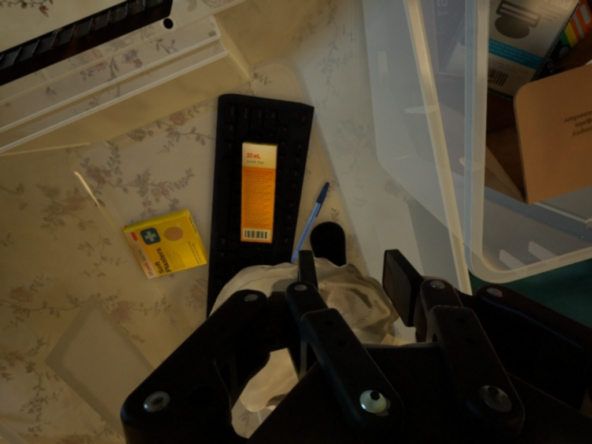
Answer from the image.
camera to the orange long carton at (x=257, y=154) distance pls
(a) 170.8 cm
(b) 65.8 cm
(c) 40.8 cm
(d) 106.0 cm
(c) 40.8 cm

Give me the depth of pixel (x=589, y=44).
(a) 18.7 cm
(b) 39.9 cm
(b) 39.9 cm

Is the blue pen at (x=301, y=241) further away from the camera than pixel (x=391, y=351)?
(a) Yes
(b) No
(a) Yes

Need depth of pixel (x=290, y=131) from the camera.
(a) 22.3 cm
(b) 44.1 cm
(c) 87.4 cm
(b) 44.1 cm

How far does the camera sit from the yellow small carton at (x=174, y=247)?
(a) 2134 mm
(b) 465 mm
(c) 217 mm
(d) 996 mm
(b) 465 mm

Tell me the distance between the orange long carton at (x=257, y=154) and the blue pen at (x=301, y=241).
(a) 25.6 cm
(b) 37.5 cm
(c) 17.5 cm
(c) 17.5 cm

